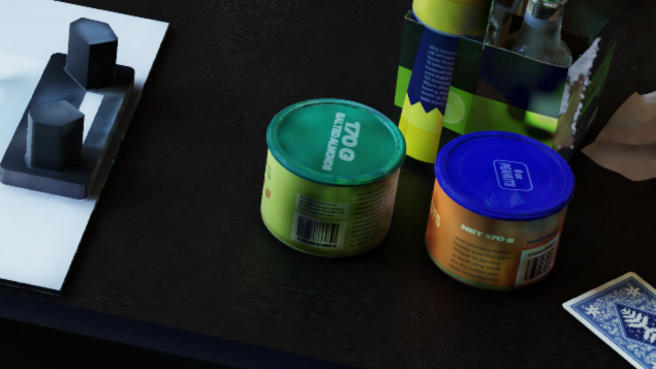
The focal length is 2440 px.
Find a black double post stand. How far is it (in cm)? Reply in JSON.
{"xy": [52, 149], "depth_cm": 153.8}
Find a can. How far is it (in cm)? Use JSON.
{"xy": [514, 243], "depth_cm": 150.1}
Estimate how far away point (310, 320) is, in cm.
148.8
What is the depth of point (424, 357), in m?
1.473
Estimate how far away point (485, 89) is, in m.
1.562
